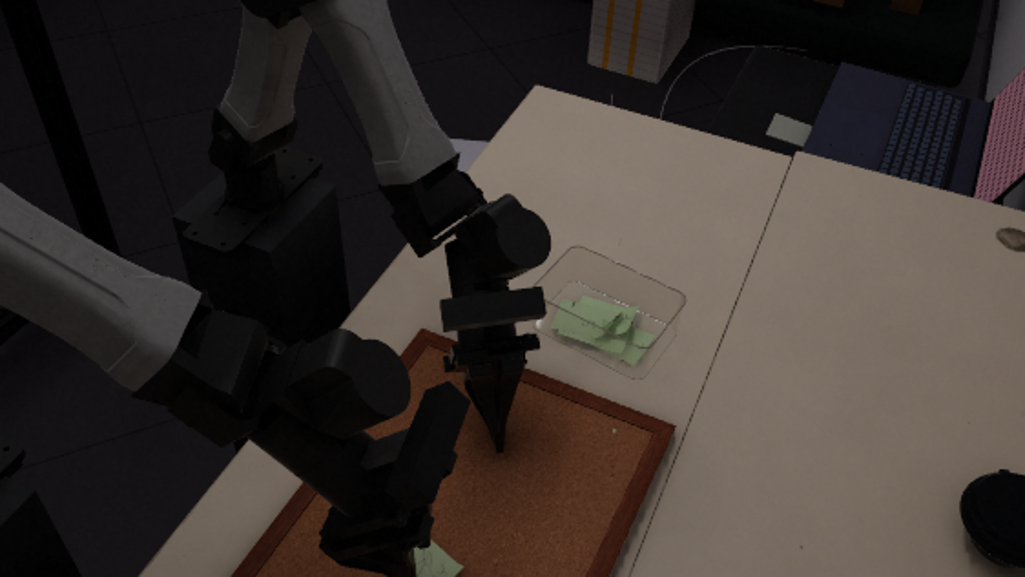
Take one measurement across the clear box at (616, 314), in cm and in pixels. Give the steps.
Physical size ≈ 16.2 cm
Opposite edges: (541, 277), (671, 342)
Size in pixels = √((671 − 541)² + (342 − 277)²) = 145 px
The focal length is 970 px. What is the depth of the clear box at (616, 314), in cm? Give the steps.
Depth = focal length × physical size / size in pixels = 970 × 16.2 / 145 = 108.4 cm
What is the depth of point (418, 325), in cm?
109.6
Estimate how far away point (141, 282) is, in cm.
63.5
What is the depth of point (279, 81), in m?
0.995
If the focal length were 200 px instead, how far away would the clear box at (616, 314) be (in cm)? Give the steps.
Depth = focal length × physical size / size in pixels = 200 × 16.2 / 145 = 22.3 cm
